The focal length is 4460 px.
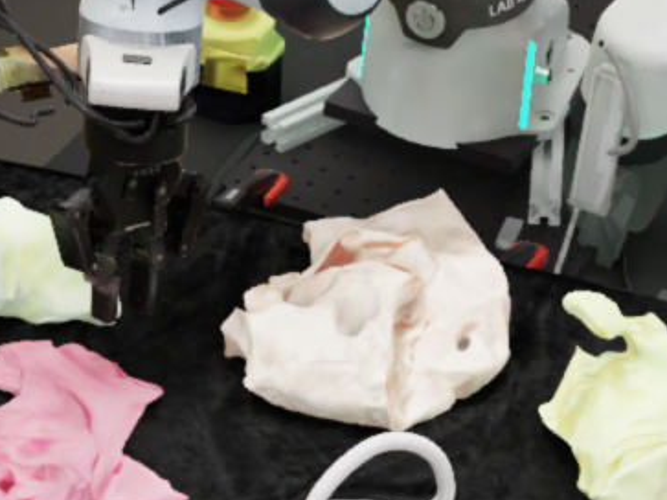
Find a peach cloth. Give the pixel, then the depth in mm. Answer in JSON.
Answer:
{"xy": [384, 340], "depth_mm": 3195}

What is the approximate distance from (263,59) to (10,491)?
2.230ft

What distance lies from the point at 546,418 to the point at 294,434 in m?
0.181

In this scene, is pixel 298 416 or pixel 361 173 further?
pixel 361 173

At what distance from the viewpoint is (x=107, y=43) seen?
312.9cm

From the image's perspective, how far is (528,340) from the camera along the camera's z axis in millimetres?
3300

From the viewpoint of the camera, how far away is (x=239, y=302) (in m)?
3.331

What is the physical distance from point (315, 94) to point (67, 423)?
58.3cm

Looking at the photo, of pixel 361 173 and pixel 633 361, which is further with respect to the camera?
pixel 361 173

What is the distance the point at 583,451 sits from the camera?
3.138 m

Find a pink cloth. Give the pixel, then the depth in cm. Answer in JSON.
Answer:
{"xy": [48, 429], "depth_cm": 317.1}

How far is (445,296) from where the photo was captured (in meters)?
3.239

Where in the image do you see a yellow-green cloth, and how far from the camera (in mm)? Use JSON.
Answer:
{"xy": [645, 427], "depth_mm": 3126}

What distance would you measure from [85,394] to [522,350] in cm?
32.7

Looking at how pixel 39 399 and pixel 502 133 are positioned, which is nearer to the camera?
pixel 39 399

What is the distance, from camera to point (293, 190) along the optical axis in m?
3.599

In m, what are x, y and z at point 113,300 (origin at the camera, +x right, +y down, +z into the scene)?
(-0.158, 0.036, 3.208)

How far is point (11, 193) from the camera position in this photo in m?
3.448

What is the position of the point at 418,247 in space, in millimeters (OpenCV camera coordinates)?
(61, -2, 3243)

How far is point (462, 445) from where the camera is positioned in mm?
3187
